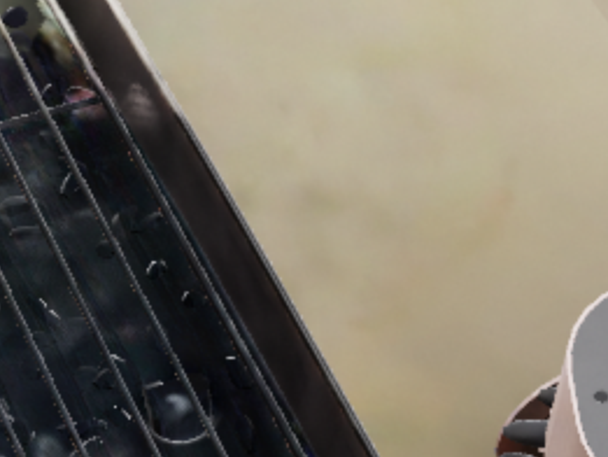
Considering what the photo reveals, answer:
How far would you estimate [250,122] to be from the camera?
2168 millimetres

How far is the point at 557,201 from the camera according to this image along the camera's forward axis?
212.5cm

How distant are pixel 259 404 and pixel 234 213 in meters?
0.084

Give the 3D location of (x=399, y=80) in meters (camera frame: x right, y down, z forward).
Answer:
(0.098, -0.152, 2.223)

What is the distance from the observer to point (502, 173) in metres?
2.145

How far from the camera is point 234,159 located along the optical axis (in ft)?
6.996

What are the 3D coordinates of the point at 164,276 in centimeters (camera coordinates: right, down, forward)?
(-6.3, 2.2, 98.3)

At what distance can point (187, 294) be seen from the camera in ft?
3.185

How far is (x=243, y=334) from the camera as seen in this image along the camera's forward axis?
962mm

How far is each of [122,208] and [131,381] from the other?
10.6cm

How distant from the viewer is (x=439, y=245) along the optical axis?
2076 mm

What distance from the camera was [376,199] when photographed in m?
2.110

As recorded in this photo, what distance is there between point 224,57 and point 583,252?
42.8 cm

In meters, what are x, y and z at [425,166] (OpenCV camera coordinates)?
(0.120, -0.061, 2.144)

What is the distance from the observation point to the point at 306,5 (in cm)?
228.9
